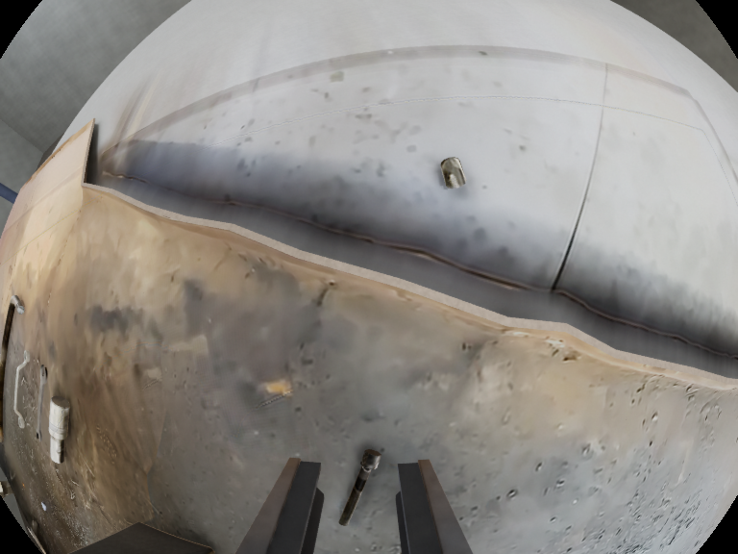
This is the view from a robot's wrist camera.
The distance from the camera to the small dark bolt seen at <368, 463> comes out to 130 mm.
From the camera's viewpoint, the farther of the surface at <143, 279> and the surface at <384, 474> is the surface at <143, 279>.
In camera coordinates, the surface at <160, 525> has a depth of 129 mm.
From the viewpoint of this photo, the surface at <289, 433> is 146 mm away.
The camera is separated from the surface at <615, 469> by 111 mm.
